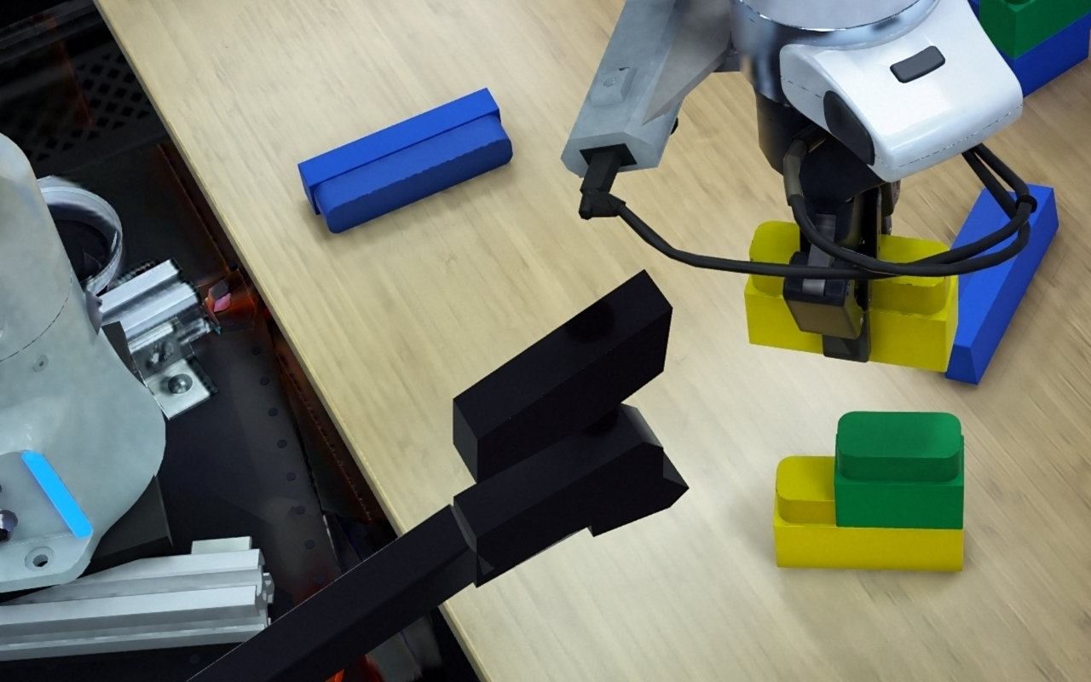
The green block located at [874, 486] width?
About 63 mm.
So how far is the green block located at [874, 486] from the large yellow block located at [857, 548]?
55 mm
